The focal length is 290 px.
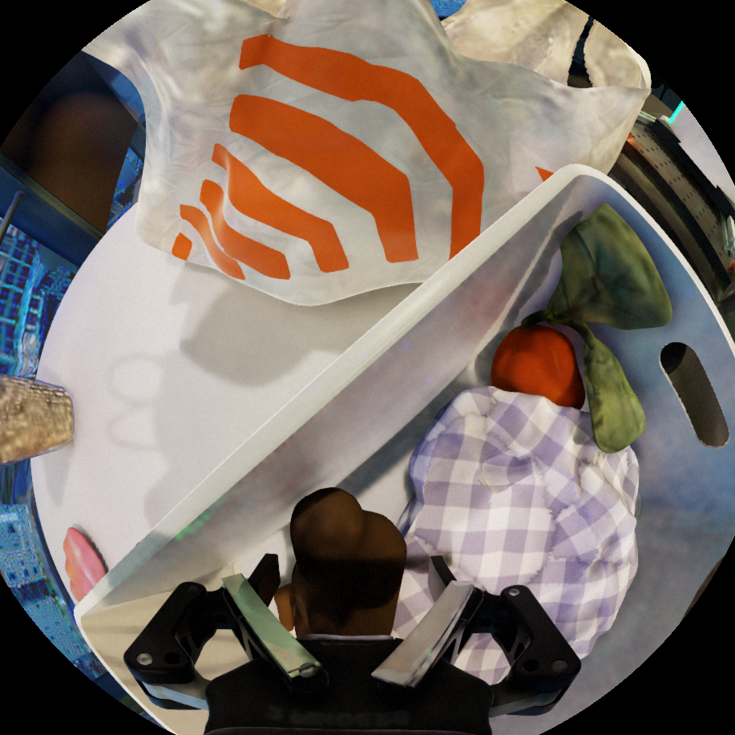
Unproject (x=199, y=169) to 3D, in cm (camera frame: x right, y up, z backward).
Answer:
(-11.1, 13.2, -13.5)

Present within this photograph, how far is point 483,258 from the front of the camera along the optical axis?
7.3 cm

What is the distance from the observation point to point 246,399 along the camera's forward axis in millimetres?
239

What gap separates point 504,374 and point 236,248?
205mm

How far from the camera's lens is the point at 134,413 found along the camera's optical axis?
0.248m

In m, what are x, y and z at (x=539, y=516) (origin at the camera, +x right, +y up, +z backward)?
(0.114, -0.098, -0.148)

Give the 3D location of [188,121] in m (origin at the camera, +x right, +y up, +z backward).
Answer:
(-0.093, 0.129, -0.089)

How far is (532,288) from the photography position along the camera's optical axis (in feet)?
0.543

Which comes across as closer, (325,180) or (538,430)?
(325,180)

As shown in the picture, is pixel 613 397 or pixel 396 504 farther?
pixel 396 504

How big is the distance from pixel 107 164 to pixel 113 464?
1.653m

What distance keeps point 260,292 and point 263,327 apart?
0.039 m

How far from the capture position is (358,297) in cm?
25.0

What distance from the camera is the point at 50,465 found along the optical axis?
0.246 metres

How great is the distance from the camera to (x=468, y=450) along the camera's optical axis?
0.524ft

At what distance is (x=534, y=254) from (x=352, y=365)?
0.362ft

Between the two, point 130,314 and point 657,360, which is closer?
point 657,360

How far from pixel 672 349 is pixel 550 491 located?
194 millimetres

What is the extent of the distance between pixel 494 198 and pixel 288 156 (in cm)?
11.3

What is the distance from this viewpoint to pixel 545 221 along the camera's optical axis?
0.090 meters

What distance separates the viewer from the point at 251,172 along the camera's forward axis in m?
0.120

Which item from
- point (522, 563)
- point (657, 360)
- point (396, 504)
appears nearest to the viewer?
point (657, 360)

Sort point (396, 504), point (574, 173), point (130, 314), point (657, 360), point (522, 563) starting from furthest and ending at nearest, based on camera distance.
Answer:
point (130, 314), point (396, 504), point (522, 563), point (657, 360), point (574, 173)
